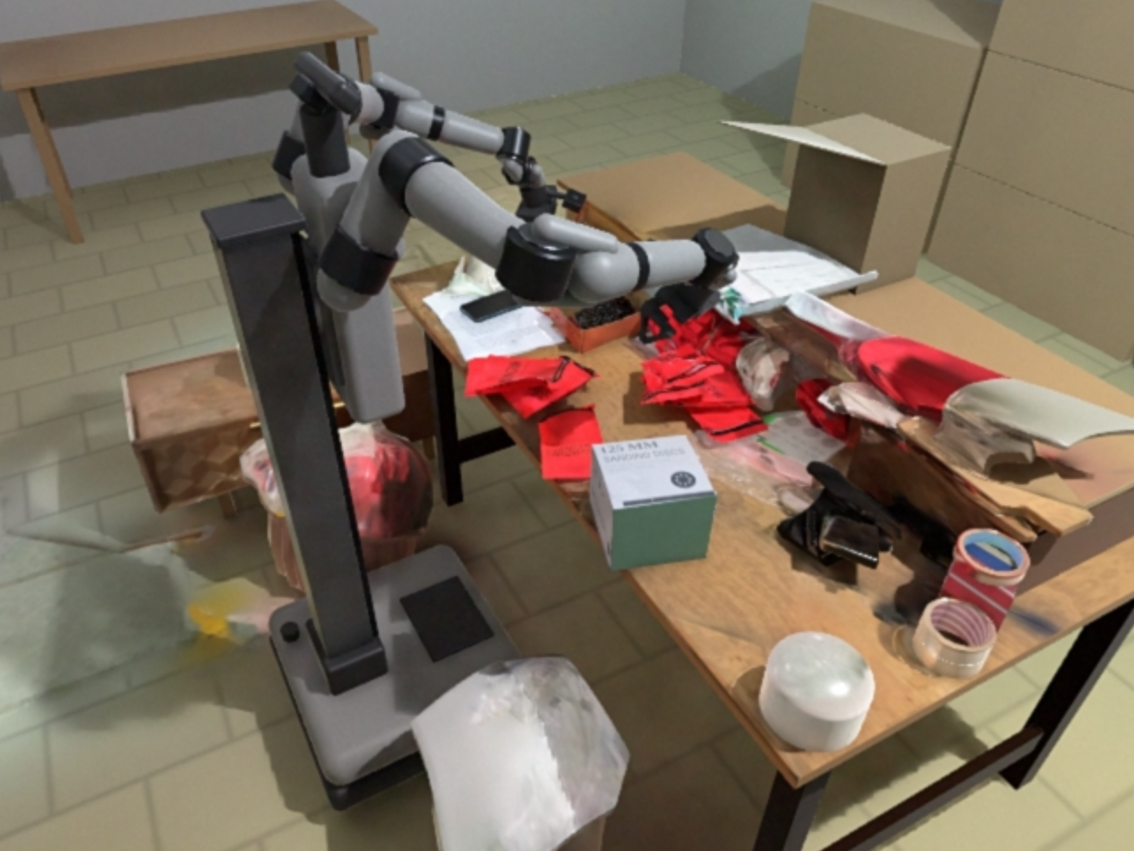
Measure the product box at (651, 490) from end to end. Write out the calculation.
Real span ≈ 19.9 cm
Edge pixels: (646, 438), (660, 563)
Apparent span = √((660 − 646)² + (563 − 438)²) = 126 px
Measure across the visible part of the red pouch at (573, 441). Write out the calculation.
Real span ≈ 11.2 cm
Edge pixels: (540, 444), (602, 439)
Apparent span = √((602 − 540)² + (444 − 439)²) = 62 px
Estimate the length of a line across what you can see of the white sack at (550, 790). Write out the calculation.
Real span ≈ 33.7 cm
Edge pixels: (433, 817), (624, 774)
Apparent span = √((624 − 433)² + (817 − 774)²) = 196 px
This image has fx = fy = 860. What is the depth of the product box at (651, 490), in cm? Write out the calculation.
Depth = focal length × real span ÷ apparent span = 860 × 19.9 ÷ 126 = 135.8 cm
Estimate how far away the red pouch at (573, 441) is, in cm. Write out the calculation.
Depth = focal length × real span ÷ apparent span = 860 × 11.2 ÷ 62 = 155.4 cm
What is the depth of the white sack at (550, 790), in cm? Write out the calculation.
Depth = focal length × real span ÷ apparent span = 860 × 33.7 ÷ 196 = 147.9 cm
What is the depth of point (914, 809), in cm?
158.0
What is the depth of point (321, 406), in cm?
141.7
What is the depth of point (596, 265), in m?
1.009
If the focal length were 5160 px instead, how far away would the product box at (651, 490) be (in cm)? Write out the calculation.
Depth = focal length × real span ÷ apparent span = 5160 × 19.9 ÷ 126 = 815.0 cm
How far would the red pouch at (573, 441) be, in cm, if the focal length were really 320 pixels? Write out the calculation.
Depth = focal length × real span ÷ apparent span = 320 × 11.2 ÷ 62 = 57.8 cm
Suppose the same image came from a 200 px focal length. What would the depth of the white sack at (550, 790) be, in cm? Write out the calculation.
Depth = focal length × real span ÷ apparent span = 200 × 33.7 ÷ 196 = 34.4 cm
